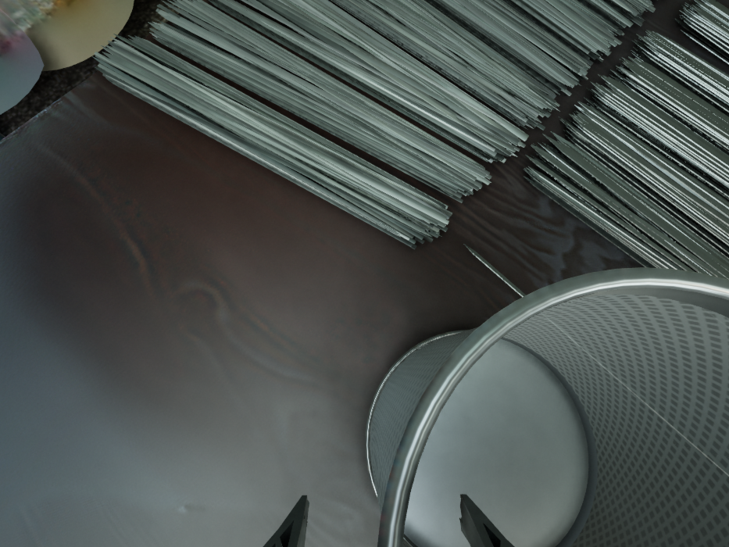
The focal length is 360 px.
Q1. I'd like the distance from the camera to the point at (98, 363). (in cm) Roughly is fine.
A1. 25 centimeters

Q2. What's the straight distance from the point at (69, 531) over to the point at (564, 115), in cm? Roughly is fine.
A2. 47 centimeters

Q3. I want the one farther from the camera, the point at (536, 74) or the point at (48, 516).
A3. the point at (536, 74)

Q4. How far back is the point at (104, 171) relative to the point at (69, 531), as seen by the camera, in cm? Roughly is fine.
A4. 6 centimeters

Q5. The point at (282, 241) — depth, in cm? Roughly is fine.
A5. 28 centimeters

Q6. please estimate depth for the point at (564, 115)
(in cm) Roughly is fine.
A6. 31 centimeters

